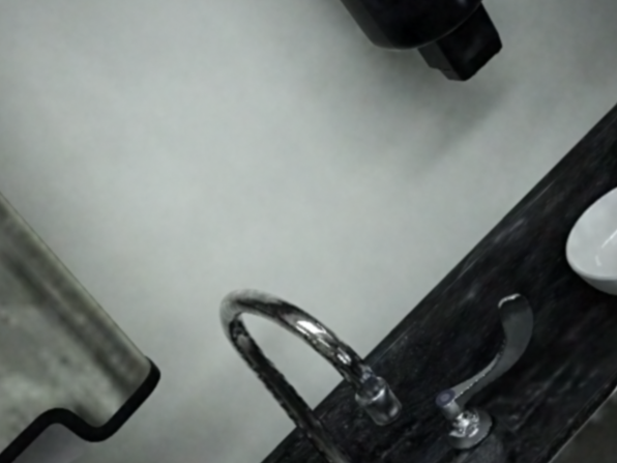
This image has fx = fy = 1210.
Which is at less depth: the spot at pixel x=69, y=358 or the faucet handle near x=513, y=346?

The spot at pixel x=69, y=358.

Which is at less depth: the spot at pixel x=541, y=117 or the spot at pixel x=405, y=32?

The spot at pixel x=405, y=32.

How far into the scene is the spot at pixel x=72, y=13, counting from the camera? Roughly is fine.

Roughly 88 cm from the viewpoint.

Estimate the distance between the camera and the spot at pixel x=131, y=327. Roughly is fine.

About 94 cm.

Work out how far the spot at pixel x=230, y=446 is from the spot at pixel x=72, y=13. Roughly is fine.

That's roughly 38 cm.

